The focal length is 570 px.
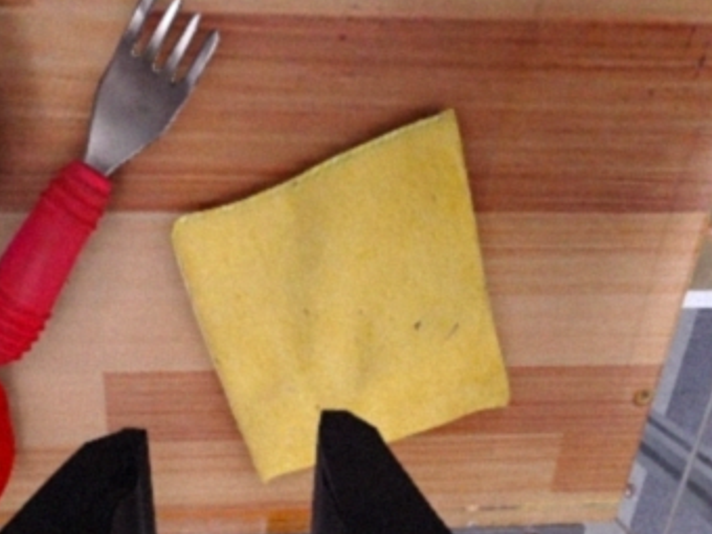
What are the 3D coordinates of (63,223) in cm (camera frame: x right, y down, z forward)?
(-9.4, -1.4, 16.9)

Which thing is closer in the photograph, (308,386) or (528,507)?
(308,386)

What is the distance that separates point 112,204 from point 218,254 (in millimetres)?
40

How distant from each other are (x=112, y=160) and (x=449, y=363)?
14.2 cm

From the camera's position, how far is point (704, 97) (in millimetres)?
227

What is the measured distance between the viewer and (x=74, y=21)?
170 mm

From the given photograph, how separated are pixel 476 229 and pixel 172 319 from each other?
11.3cm

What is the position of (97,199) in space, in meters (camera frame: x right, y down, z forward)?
(-0.084, -0.021, 0.172)

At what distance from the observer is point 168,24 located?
0.572 feet

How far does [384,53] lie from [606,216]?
0.331 ft

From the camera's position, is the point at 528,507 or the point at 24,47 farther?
the point at 528,507

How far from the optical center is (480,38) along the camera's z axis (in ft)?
0.664

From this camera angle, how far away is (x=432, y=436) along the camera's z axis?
23.9cm

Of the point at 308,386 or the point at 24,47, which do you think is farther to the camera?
the point at 308,386

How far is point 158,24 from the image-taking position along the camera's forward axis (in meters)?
0.174

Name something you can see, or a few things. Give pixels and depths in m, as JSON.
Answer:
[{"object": "yellow napkin", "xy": [319, 264], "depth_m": 0.202}]

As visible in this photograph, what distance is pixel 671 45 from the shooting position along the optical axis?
21.9cm

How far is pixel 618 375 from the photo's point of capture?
9.89 inches
